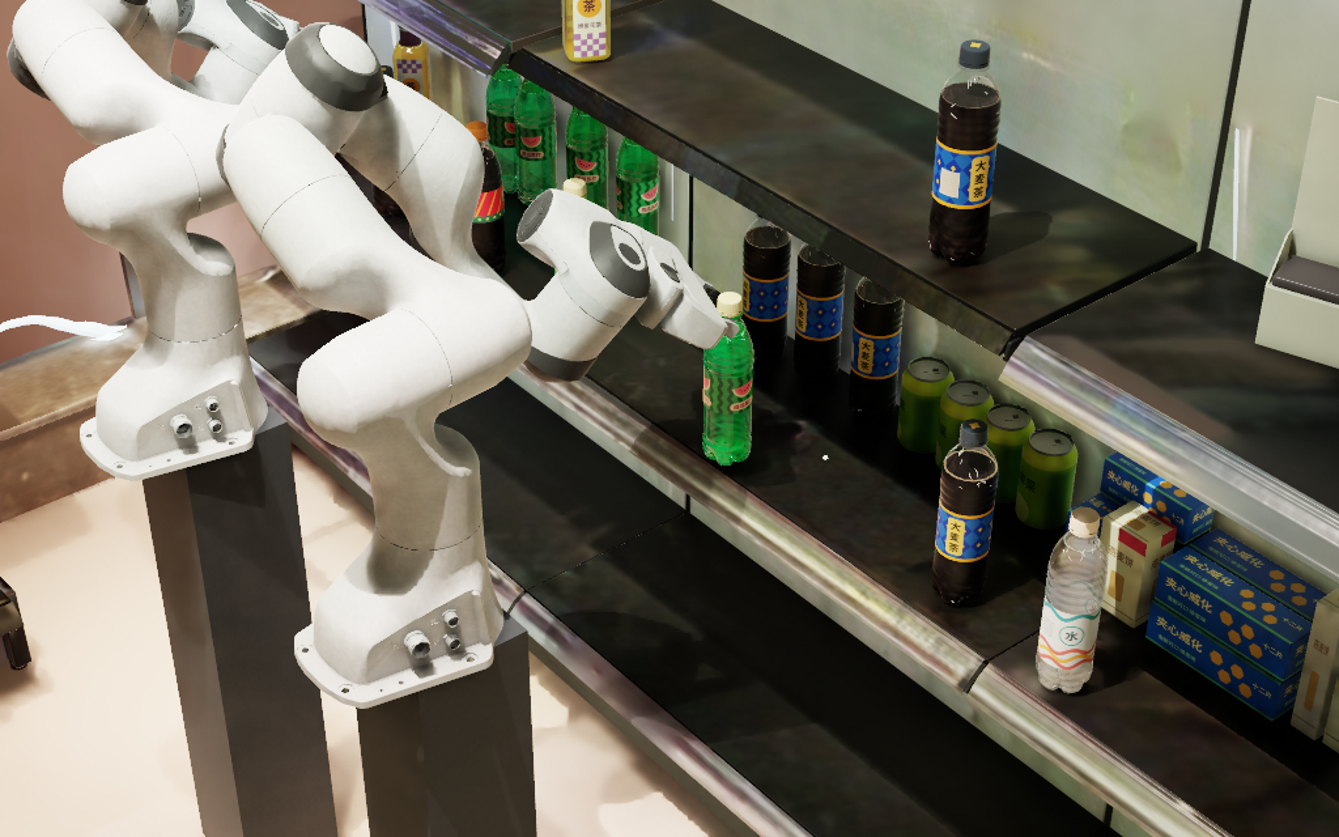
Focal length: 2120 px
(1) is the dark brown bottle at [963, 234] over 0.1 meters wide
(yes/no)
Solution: no
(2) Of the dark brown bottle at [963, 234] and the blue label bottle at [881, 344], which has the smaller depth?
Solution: dark brown bottle
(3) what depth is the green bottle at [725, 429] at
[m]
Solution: 2.6
